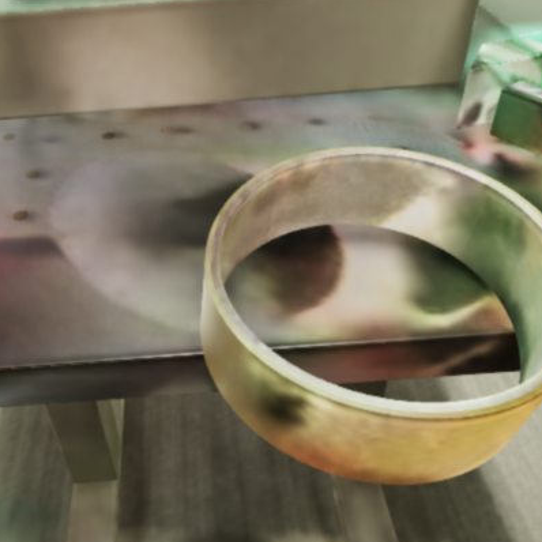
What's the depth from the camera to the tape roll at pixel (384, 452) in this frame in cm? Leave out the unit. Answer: 12
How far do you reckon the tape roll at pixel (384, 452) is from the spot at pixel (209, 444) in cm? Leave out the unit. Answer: 103
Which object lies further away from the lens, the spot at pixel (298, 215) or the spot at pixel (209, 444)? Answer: spot at pixel (209, 444)
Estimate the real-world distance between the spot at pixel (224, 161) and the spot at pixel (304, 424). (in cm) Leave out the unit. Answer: 12
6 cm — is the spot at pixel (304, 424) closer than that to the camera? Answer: No
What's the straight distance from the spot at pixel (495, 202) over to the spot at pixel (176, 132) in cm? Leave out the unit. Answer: 13
